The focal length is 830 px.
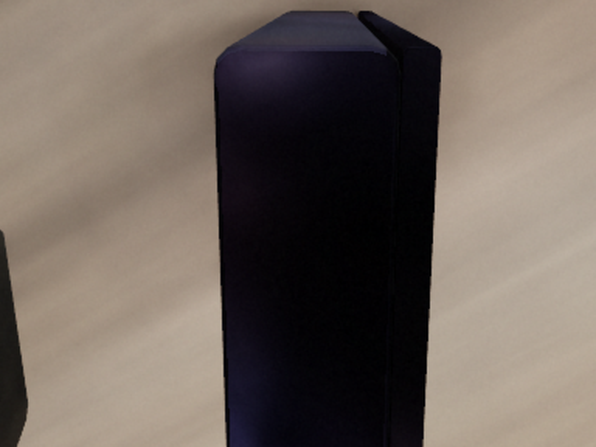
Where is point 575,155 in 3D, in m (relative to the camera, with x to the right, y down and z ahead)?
(0.076, -0.018, 0.225)

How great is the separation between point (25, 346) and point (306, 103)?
0.606 ft

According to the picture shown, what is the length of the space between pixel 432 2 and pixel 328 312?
0.469 feet

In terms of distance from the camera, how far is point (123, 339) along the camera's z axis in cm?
24.4

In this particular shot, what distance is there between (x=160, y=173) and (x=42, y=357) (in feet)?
0.220

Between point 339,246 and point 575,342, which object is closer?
point 339,246

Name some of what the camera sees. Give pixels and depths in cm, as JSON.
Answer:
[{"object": "black eraser", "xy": [309, 244], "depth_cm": 9.1}]

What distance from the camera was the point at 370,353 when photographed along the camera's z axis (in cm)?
9.5

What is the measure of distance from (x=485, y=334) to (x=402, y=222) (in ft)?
0.523

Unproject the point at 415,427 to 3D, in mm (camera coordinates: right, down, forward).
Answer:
(14, 24, 97)

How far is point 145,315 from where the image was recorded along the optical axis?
0.242 metres

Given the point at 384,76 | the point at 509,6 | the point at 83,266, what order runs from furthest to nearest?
the point at 83,266 → the point at 509,6 → the point at 384,76

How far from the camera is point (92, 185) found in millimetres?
232

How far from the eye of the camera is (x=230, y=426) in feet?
0.321

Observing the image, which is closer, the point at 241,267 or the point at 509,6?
the point at 241,267

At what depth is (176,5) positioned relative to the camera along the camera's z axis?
0.717ft

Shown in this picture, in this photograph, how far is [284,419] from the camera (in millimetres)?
97

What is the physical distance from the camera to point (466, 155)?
8.91 inches
